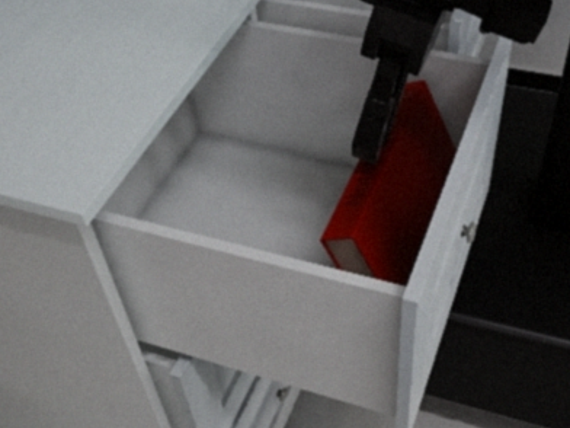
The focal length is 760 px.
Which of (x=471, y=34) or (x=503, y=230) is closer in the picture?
(x=471, y=34)

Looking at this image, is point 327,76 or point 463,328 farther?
point 463,328

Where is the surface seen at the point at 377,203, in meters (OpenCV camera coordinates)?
(0.091, -0.011, 0.755)

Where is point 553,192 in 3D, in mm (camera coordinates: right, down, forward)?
(400, -32, 1130)

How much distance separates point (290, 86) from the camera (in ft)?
3.205

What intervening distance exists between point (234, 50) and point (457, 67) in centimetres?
28.1

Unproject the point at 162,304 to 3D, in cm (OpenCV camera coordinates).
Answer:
(-12.6, 9.4, 78.9)

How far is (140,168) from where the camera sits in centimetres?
97.4

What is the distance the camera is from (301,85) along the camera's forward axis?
96.8 cm

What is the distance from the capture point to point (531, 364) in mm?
1084

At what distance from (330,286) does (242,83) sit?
1.407ft

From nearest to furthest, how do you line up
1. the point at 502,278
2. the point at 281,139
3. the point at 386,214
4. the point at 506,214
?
1. the point at 386,214
2. the point at 281,139
3. the point at 502,278
4. the point at 506,214

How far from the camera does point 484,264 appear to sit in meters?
1.143

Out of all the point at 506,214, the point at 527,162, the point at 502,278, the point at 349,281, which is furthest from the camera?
the point at 527,162

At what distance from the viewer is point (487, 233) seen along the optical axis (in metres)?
1.186

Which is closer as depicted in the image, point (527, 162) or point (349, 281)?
point (349, 281)

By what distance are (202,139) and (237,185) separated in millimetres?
113

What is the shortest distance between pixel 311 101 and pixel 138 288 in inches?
13.64

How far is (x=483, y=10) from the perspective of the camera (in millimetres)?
635

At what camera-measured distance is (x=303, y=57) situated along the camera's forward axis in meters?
0.937

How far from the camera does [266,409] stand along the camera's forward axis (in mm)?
1171

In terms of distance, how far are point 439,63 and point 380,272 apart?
0.270m

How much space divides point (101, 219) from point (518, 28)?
16.00 inches
